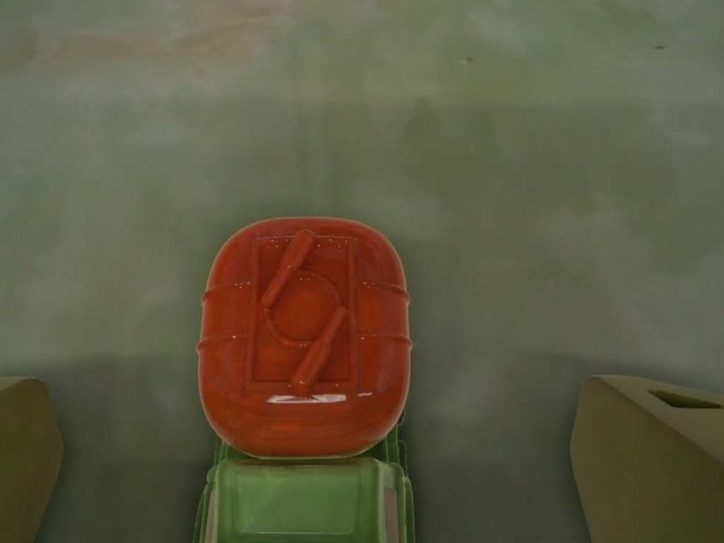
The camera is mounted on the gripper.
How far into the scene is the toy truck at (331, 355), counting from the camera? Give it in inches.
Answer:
about 2.8 in
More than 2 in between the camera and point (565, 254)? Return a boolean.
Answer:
true
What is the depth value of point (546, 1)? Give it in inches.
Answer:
about 5.7 in
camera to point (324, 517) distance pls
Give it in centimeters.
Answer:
about 6.9 cm
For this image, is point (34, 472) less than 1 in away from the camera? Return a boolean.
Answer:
false
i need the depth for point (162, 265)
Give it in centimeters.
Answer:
about 11.5 cm
